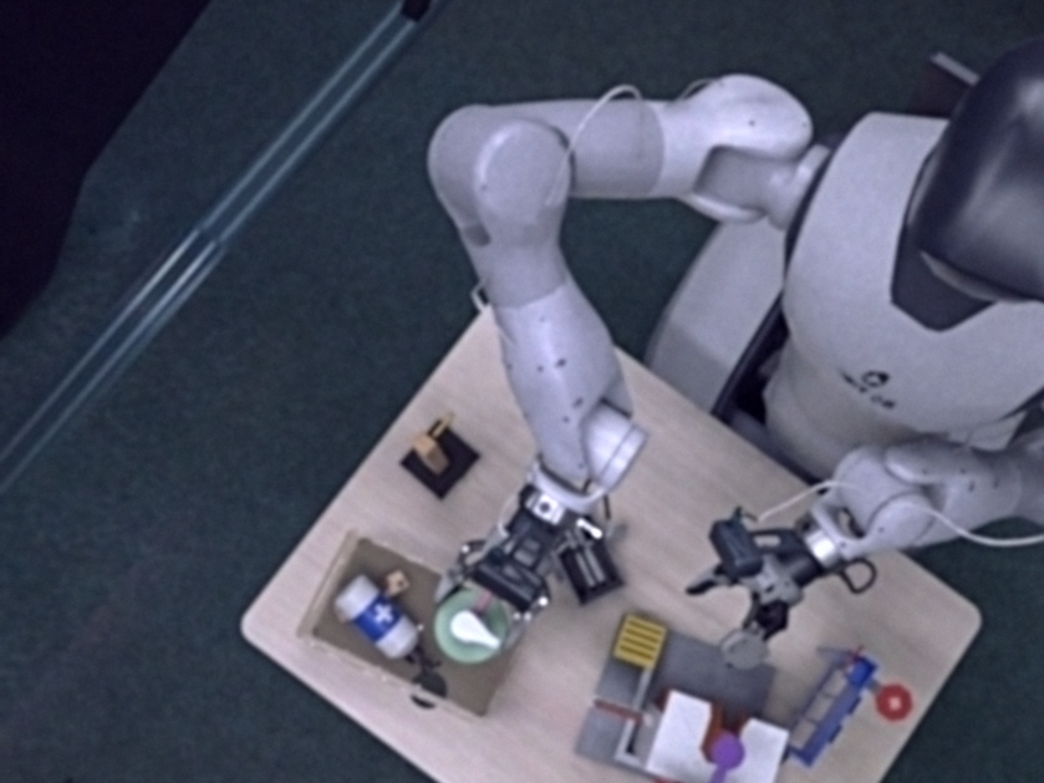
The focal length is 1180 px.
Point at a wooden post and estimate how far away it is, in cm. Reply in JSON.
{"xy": [448, 453], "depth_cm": 156.4}
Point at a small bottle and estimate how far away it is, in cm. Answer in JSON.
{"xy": [380, 629], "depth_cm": 147.0}
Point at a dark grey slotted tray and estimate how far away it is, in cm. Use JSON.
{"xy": [596, 540], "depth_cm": 154.3}
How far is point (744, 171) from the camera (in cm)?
118.7
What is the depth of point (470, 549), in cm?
126.9
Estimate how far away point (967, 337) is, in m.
1.103
